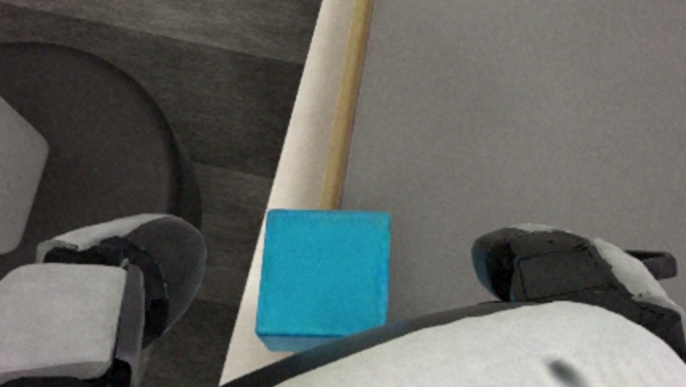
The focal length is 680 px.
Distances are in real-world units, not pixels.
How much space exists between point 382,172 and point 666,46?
0.417ft

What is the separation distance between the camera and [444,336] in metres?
0.082

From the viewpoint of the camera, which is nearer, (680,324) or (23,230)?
(680,324)

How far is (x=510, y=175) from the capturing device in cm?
25.8

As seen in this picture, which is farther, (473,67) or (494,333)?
(473,67)

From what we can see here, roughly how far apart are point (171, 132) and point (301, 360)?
2.788ft

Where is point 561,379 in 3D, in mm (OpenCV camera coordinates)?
(24, 20, 74)

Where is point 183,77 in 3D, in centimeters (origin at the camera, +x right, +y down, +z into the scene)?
(-26.7, -19.5, 115.3)

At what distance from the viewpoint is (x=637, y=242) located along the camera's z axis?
0.817ft

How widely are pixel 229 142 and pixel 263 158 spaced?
62 millimetres

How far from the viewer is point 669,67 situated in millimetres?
272

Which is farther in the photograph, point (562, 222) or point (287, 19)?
point (287, 19)

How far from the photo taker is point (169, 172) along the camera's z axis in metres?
0.872

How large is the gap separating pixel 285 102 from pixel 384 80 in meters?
0.878

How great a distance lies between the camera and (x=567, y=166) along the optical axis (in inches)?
10.19

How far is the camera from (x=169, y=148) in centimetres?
88.5

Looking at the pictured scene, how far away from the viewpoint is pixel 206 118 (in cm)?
112.8

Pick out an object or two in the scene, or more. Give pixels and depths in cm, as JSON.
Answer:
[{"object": "blue cube", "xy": [311, 287], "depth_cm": 20.4}]
